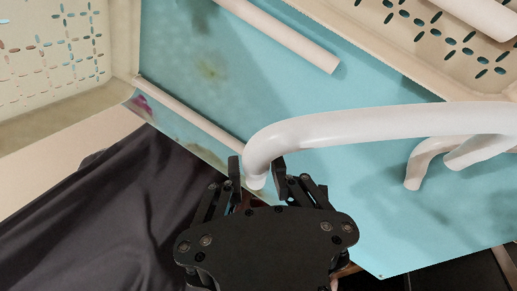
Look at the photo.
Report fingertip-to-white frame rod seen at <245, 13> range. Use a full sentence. The white frame rod seen at <245, 13> sits 17.8 cm from the gripper's fingertips.
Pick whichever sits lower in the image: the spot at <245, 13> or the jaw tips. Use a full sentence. In the image, the jaw tips appear lower than the spot at <245, 13>.
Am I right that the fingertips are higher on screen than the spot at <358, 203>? Yes.
